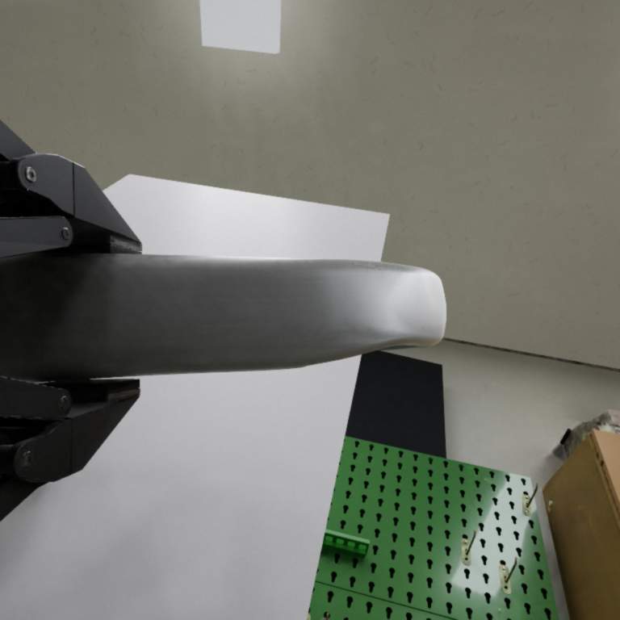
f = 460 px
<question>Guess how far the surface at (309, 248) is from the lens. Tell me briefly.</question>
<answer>Depth: 85.3cm.</answer>
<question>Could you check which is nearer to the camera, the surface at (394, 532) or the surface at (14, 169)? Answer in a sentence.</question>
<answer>The surface at (14, 169) is nearer the lens.</answer>
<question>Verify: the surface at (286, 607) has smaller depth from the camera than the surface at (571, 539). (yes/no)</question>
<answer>yes</answer>
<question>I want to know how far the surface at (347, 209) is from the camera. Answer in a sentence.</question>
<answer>I'd say 100.4cm.</answer>
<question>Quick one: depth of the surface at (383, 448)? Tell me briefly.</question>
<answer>157.7cm.</answer>
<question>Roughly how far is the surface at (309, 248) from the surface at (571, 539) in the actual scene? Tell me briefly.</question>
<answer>133.4cm</answer>
